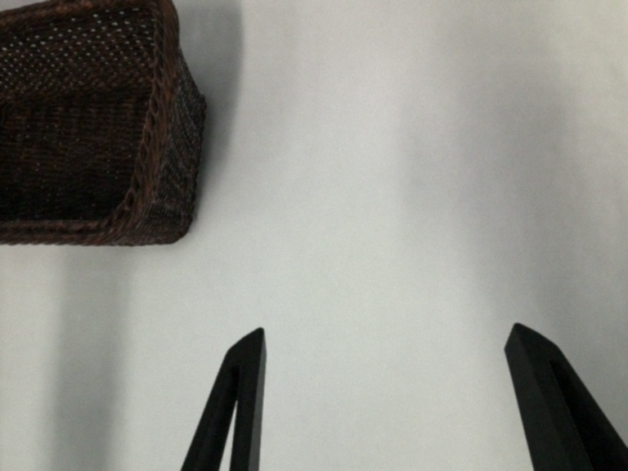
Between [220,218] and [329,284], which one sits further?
[220,218]

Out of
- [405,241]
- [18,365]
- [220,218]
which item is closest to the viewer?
[405,241]

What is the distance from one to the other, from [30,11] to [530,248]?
16.10 inches

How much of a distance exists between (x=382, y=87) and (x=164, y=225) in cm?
19.5

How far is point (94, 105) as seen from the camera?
1.597 feet

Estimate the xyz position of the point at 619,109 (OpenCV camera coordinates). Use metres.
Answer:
(0.198, -0.081, 0.340)

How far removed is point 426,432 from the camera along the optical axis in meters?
0.329

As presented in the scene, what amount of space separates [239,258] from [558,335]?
0.746 ft

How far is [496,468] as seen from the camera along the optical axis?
0.311 metres

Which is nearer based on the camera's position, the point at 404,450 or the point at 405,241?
the point at 404,450

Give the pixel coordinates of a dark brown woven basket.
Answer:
[157,176]

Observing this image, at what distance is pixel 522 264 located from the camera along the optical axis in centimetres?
33.6

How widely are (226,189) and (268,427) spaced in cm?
18.6

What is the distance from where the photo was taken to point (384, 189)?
0.381 metres

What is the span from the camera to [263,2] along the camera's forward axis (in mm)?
465

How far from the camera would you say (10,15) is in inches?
16.37

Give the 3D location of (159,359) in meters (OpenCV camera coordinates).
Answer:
(-0.120, 0.096, 0.407)

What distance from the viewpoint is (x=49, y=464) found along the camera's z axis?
41.6cm
